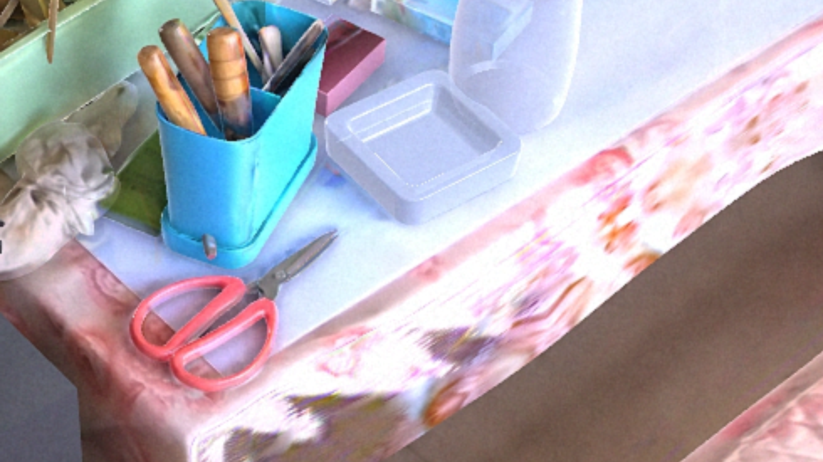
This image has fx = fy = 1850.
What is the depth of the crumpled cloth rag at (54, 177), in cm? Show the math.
Actual size ≈ 8.2 cm
Edges: (16, 166), (117, 196)
Apparent size = √((117 - 16)² + (196 - 166)²) = 105 px
Depth = focal length · actual size / apparent size = 1850 · 8.2 / 105 = 144.5 cm
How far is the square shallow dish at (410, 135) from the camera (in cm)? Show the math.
Actual size ≈ 12.8 cm
Edges: (353, 179), (491, 111)
Apparent size = √((491 - 353)² + (179 - 111)²) = 154 px
Depth = focal length · actual size / apparent size = 1850 · 12.8 / 154 = 153.8 cm
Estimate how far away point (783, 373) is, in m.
2.01
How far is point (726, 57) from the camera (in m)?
1.65
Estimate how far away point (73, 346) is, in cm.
133.4
